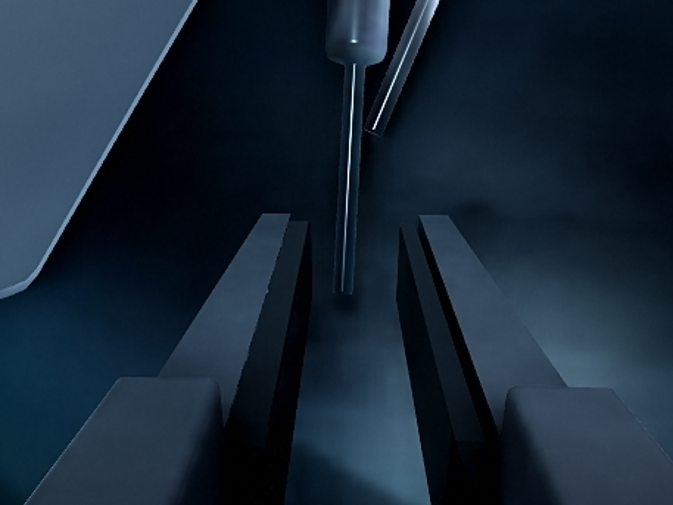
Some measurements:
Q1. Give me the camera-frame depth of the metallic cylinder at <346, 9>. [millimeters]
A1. 89 millimeters or so.

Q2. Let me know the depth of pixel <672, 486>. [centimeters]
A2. Pixel <672, 486> sits about 2.7 centimeters away.

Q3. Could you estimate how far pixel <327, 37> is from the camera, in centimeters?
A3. About 9.2 centimeters.

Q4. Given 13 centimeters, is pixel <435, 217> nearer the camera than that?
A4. Yes.

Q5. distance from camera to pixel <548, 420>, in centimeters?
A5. Depth: 3.2 centimeters.

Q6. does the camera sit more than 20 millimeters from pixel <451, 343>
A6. Yes.

